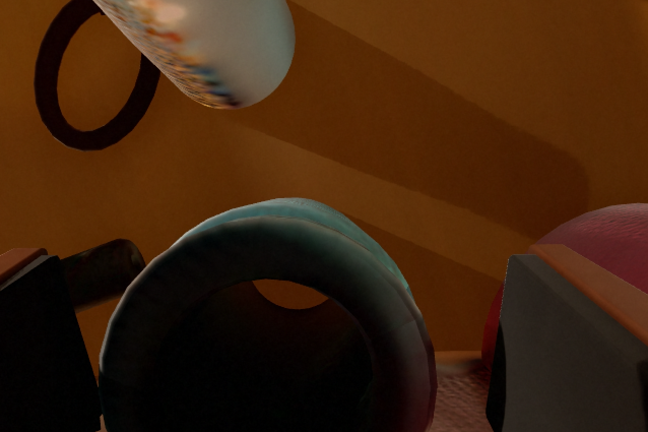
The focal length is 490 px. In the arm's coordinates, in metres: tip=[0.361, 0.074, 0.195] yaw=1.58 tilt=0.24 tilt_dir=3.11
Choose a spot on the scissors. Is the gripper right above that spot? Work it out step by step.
Scissors: at (43, 78)
Spot straight below the gripper: (300, 253)
Error right in the image ≈ -0.081 m
Error up in the image ≈ 0.058 m
Image right, in the arm's axes = (cos(yaw), sin(yaw)) = (cos(1.58), sin(1.58)) = (-0.009, 1.000)
Image up, in the arm's axes = (-sin(yaw), cos(yaw)) = (-1.000, -0.009)
Move = error right × image right + error up × image up = -0.081 × (-0.009, 1.000) + 0.058 × (-1.000, -0.009) = (-0.057, -0.082) m
Target = tip + move = (0.361, 0.074) + (-0.057, -0.082) = (0.304, -0.008) m
Distance to move = √((-0.057)² + (-0.082)²) = 0.100 m
Lined up (within 0.02 m)? 0.100 ≥ 0.02, so no
